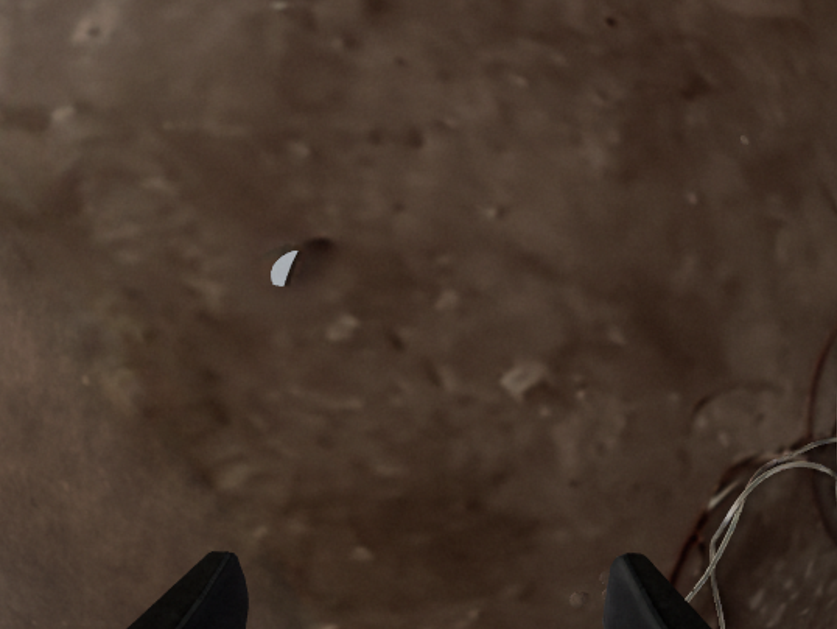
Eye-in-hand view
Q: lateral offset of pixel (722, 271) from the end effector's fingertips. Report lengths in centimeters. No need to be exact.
21 centimeters right
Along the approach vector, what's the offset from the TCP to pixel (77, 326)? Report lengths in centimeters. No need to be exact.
27 centimeters
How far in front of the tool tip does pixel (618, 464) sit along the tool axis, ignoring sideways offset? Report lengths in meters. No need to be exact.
0.23 meters
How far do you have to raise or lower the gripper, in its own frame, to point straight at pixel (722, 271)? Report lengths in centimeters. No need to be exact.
6 centimeters down
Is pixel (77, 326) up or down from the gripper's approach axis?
Down
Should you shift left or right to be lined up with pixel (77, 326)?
Left
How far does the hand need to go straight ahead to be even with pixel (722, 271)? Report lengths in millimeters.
292 millimeters
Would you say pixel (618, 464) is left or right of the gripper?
Right
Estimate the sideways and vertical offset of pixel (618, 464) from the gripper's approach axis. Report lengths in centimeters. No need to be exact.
13 centimeters right / 18 centimeters down
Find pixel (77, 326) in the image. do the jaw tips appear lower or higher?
Lower
